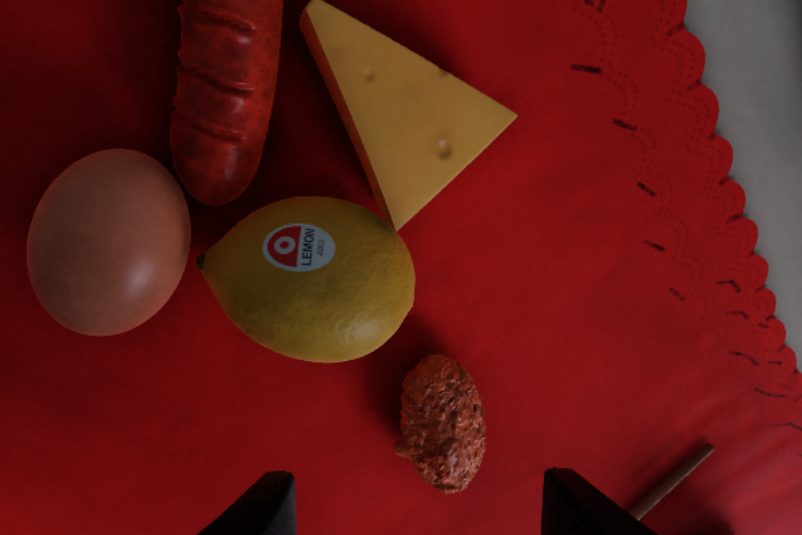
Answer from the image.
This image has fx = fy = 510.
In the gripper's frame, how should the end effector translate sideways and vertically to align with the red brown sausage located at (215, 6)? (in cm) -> Left by 5.1 cm, up by 11.9 cm.
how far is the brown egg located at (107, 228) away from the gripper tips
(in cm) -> ~10.6 cm.
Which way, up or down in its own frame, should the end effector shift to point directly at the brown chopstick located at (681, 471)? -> Down.
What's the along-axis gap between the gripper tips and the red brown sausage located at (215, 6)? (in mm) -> ~34 mm.
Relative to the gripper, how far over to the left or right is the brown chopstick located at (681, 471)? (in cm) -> Right by 15.8 cm.
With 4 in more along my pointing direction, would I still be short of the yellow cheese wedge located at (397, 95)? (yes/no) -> No.
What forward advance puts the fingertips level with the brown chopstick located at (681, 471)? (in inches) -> ~6.2 in.
